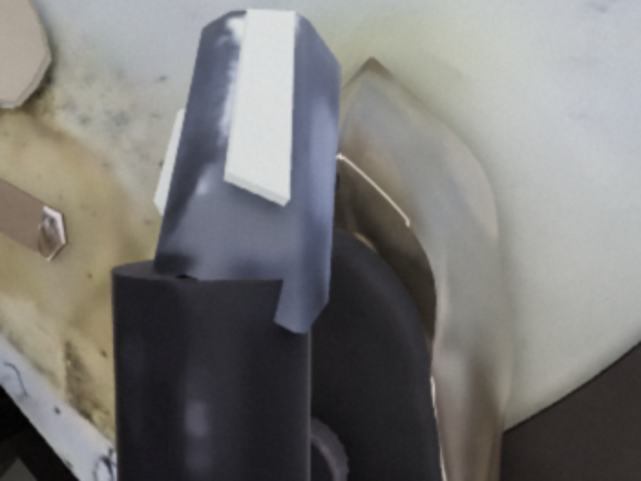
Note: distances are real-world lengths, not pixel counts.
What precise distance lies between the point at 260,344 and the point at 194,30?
0.539 feet

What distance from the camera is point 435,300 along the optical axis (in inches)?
5.41

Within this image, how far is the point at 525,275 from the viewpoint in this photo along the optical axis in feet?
0.56

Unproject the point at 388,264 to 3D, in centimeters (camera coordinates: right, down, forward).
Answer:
(1.8, 0.7, 14.5)

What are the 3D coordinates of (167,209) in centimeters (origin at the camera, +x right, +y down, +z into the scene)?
(-2.4, -0.5, 7.4)

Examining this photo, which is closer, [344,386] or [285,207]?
[285,207]

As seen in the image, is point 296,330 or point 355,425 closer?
point 296,330

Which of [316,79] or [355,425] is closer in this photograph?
[316,79]

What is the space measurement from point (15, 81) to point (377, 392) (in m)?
0.21

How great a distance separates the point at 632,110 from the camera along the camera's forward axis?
0.520ft

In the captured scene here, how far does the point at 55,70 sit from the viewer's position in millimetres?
216

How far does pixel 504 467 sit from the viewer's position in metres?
0.17

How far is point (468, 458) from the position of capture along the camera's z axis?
0.463ft

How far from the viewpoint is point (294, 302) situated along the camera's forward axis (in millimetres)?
71

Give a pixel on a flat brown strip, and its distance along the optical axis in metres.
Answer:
(0,200), 0.230 metres

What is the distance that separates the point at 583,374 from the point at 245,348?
0.14m

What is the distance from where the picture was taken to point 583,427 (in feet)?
0.54
